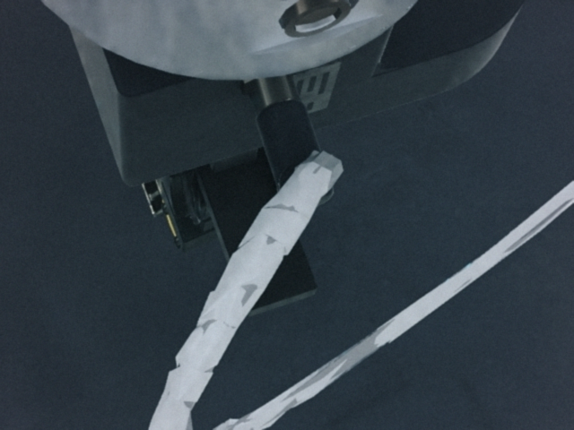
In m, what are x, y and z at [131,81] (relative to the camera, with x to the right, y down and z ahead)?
(-0.033, -0.028, 0.302)

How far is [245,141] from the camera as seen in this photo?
356 mm

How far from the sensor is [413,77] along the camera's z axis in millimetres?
356

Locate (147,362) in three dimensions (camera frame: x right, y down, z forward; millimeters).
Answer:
(-66, 70, 682)

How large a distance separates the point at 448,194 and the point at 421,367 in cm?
9.2

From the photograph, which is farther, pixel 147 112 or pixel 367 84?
pixel 367 84

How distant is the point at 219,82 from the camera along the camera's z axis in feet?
1.025

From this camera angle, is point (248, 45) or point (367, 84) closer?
point (248, 45)

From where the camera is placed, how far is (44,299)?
2.265 feet

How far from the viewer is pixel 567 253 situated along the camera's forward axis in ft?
2.353

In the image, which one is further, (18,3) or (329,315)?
(18,3)

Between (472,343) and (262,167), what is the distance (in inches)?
13.41

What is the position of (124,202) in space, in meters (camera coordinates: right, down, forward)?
(-0.081, -0.006, 0.712)

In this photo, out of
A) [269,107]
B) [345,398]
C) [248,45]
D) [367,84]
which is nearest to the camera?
[248,45]

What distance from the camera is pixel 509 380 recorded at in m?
0.690

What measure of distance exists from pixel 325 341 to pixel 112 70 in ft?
1.322

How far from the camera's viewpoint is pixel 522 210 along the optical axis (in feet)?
2.377

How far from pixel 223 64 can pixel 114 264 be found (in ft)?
1.454

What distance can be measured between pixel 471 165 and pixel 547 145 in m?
0.042

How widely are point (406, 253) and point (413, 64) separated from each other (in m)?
0.370

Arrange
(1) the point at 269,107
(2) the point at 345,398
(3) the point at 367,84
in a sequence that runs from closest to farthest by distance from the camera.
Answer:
1. (1) the point at 269,107
2. (3) the point at 367,84
3. (2) the point at 345,398

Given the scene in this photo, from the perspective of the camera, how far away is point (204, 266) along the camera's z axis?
2.303 ft

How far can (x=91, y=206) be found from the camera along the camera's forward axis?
27.95 inches
